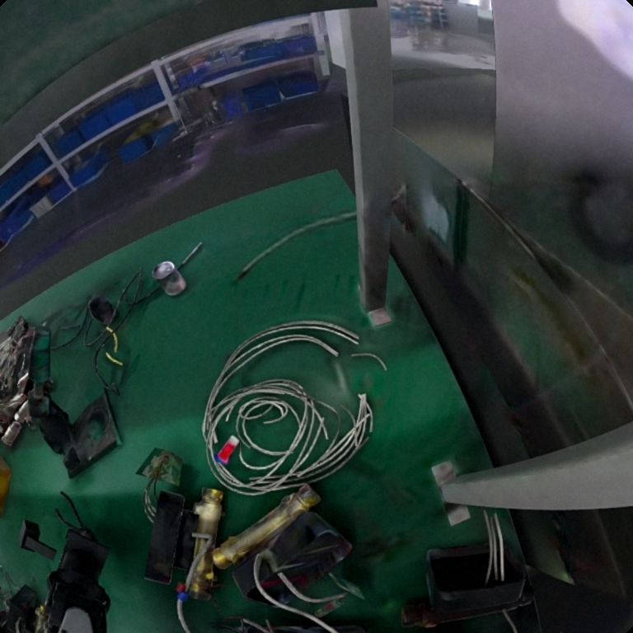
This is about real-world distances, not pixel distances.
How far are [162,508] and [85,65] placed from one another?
0.458 m

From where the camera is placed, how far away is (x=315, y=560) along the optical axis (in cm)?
29.9

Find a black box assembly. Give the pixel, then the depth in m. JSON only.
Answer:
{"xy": [293, 536], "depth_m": 0.276}

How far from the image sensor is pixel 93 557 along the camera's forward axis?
256mm

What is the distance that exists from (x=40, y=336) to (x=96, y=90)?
0.420 m

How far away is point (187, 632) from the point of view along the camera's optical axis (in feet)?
0.693

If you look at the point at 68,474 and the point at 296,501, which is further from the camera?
the point at 68,474

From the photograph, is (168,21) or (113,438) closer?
(168,21)

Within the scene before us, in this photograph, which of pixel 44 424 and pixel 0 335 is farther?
pixel 0 335

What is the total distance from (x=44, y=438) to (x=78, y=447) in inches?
4.27

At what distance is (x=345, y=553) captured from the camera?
0.301m

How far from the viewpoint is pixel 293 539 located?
0.897 feet

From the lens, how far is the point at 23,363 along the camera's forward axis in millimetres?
540

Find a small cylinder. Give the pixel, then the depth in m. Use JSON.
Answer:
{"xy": [159, 274], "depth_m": 0.588}

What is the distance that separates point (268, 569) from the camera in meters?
0.250

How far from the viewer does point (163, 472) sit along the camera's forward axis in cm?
37.1

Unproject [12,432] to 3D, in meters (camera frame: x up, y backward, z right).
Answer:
(-0.288, -0.449, -0.756)

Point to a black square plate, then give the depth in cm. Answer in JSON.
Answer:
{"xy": [80, 451], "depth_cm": 42.9}

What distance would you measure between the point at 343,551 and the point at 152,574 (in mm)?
247

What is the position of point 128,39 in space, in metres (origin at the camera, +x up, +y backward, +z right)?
(0.180, -0.113, -0.122)
